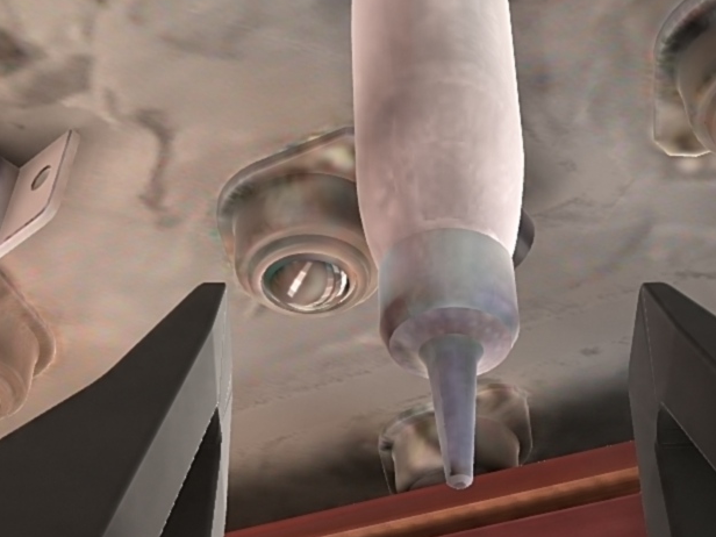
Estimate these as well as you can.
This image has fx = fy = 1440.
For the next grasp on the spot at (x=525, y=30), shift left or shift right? right
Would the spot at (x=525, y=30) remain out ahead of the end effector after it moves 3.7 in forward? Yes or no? no
